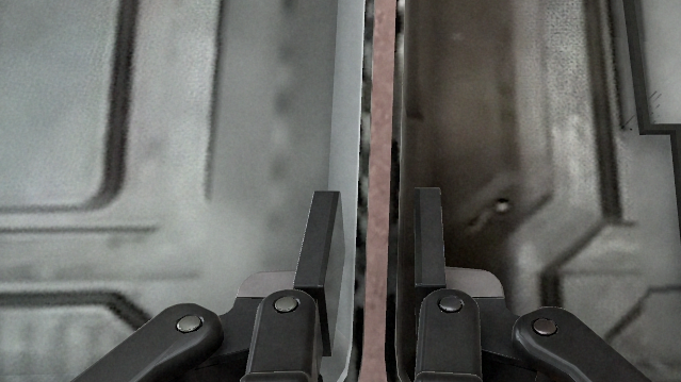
Before approaching the surface at x=190, y=64, the arm must first move 6 centimeters to the left and 2 centimeters up.
Measured at the fingertips, my distance to the surface at x=666, y=237 is 9 centimeters.
Along where the gripper points, the separation between its tips and the surface at x=190, y=64 is 5 centimeters.
